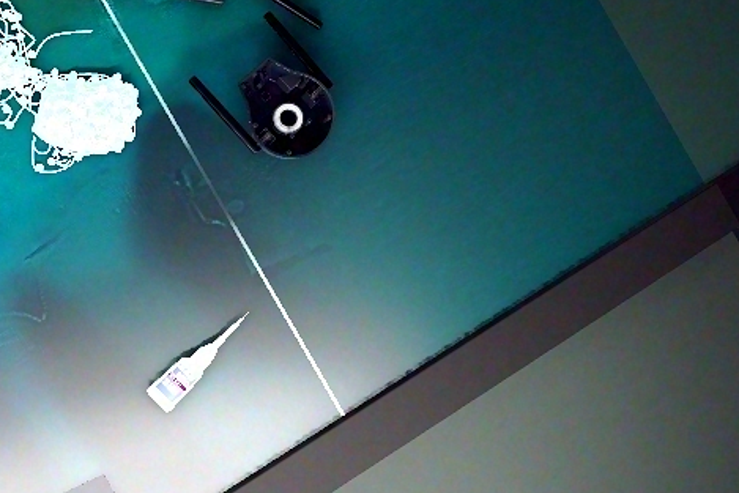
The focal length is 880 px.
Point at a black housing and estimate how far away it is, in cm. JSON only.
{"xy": [320, 122], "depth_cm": 124.5}
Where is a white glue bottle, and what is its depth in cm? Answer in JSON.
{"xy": [191, 367], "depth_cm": 118.8}
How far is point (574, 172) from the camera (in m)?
1.305
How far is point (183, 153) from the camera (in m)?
1.230
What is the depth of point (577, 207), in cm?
130.2
